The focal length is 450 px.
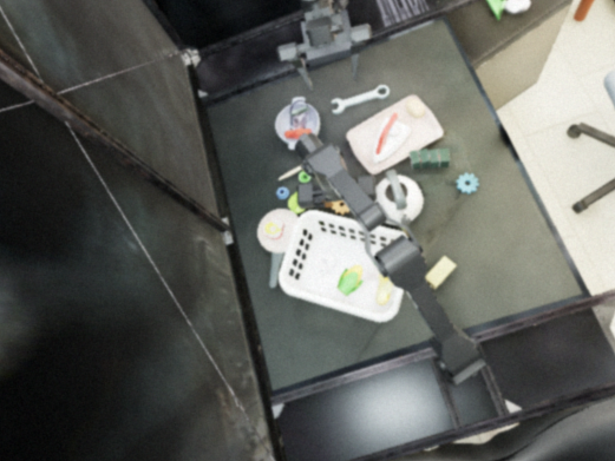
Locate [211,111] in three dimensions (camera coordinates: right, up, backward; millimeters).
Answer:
(-284, 355, -1326)

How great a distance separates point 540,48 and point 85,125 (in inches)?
64.82

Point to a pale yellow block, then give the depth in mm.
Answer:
[444, 270], 1024 mm

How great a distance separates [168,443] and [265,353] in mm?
470

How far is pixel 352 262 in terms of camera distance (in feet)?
3.602

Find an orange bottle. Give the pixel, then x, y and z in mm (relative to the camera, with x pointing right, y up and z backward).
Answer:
(584,4), at (1186, 970, -1873)

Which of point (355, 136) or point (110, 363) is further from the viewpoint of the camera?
point (355, 136)

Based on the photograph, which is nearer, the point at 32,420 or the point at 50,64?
the point at 32,420

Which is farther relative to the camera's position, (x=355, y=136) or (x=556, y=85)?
(x=556, y=85)

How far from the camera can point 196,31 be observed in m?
1.313

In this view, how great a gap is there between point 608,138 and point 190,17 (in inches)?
62.02

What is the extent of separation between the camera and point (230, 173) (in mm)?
1250

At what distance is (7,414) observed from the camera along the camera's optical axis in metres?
0.402

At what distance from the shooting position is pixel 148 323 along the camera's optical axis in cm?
67.5

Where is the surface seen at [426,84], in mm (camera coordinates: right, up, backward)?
(323, 397, -1199)

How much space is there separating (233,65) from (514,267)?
0.976 m

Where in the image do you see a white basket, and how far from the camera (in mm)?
(344, 248), 1113 mm

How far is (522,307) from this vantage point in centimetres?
99.1

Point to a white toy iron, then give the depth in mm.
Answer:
[390, 130], 1140 mm

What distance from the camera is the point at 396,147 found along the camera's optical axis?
114.7 cm

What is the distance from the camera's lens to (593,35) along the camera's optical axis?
193.7 centimetres
